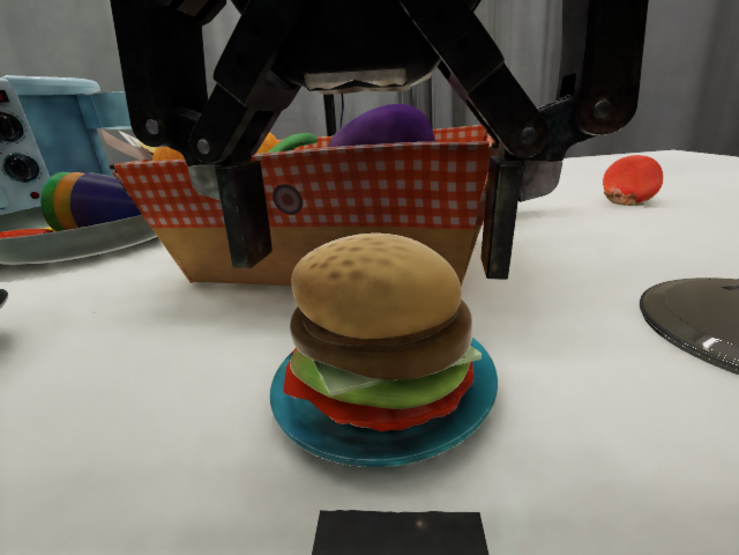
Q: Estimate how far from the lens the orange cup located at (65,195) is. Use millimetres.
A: About 434 mm
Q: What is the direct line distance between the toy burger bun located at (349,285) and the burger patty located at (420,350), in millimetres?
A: About 32 mm
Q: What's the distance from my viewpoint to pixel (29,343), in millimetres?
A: About 238 mm
